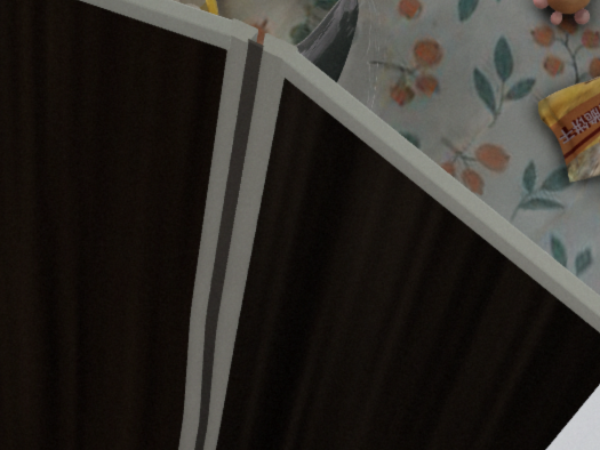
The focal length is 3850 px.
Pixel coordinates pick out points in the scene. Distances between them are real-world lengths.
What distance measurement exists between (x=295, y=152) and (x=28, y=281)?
675mm

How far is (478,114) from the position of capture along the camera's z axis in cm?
366.4

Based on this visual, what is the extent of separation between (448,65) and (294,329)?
0.600 metres

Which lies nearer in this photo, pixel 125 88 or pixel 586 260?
pixel 125 88

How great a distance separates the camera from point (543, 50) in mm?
3686

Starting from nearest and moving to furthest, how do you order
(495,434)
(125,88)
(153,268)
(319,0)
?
(125,88) → (495,434) → (153,268) → (319,0)

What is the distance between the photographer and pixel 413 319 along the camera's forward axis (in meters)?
2.876

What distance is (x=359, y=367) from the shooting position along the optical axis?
3.096 meters

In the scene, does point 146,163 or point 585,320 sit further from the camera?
point 146,163

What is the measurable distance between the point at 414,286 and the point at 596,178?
2.873 ft

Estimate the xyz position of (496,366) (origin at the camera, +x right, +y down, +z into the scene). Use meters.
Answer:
(0.144, 0.104, 2.822)

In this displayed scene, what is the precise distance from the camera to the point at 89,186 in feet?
9.970

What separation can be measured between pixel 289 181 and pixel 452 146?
853mm

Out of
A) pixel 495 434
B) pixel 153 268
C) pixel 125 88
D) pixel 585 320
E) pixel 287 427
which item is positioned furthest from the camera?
pixel 287 427

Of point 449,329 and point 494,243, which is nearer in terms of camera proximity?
point 494,243

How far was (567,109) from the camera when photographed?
365.4 centimetres

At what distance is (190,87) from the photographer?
107.39 inches

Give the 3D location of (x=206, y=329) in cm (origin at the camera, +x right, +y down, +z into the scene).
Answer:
(-8.1, 9.0, 331.9)

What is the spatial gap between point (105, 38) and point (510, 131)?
1031mm

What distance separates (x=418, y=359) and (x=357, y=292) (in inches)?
3.00

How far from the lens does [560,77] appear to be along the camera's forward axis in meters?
3.680

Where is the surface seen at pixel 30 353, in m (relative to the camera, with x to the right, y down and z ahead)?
(-0.253, 0.121, 3.616)

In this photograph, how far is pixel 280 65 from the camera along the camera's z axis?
8.541 ft
